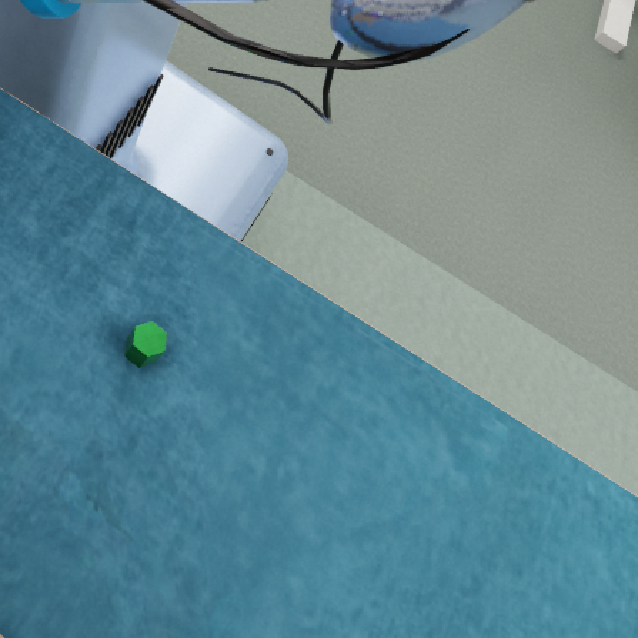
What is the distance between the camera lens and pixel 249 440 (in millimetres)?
498

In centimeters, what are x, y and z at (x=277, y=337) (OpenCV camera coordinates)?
(-2.8, 1.0, 53.1)

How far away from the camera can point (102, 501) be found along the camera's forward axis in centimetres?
44.7

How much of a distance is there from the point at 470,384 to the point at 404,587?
3.695 ft

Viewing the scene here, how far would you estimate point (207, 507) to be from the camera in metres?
0.473

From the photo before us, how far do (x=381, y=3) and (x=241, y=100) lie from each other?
1382 millimetres

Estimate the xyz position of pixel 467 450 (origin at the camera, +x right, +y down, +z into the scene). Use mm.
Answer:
(90, 78, 562)

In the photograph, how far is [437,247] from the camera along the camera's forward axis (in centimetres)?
170.7

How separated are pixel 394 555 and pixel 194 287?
0.627 feet

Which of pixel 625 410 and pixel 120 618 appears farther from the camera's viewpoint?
pixel 625 410

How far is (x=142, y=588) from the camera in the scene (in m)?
0.442

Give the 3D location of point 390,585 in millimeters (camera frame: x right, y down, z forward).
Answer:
(36, 144, 505)

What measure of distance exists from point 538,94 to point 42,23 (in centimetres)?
164.1

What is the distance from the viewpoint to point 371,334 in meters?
0.563

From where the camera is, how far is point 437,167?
70.71 inches

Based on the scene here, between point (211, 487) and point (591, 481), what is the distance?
262 mm

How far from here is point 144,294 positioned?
501 millimetres

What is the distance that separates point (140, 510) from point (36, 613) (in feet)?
0.231

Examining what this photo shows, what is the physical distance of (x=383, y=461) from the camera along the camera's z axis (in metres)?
0.532
